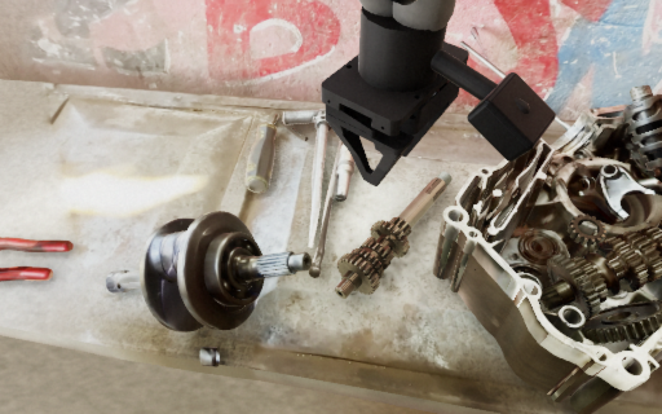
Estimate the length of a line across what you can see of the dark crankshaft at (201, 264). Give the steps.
Actual size ~ 12.8 cm
Opposite edges: (166, 221), (247, 319)
Size in pixels = sqrt((247 - 166)**2 + (319 - 221)**2) = 127 px
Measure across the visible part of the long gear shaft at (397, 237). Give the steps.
Actual size ~ 4.4 cm
Opposite edges: (379, 220), (408, 248)
Size in pixels = sqrt((408 - 379)**2 + (248 - 220)**2) = 40 px
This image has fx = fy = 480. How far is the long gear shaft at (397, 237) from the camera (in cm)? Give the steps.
Depth = focal length * actual size / size in pixels = 480 * 4.4 / 40 = 52.8 cm
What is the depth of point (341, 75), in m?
0.34
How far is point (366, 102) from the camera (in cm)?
32.0
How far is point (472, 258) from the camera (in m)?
0.44
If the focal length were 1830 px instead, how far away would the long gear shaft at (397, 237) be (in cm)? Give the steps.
Depth = focal length * actual size / size in pixels = 1830 * 4.4 / 40 = 201.3 cm
